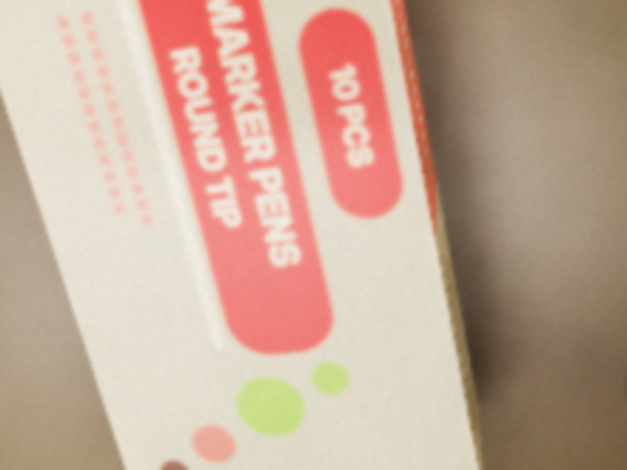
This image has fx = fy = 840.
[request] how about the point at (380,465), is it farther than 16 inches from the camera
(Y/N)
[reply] N
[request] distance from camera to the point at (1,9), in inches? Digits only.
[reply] 6.1
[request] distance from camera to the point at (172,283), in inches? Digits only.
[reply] 6.9
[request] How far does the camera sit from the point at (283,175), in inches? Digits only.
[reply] 6.4
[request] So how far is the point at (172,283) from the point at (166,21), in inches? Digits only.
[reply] 2.2
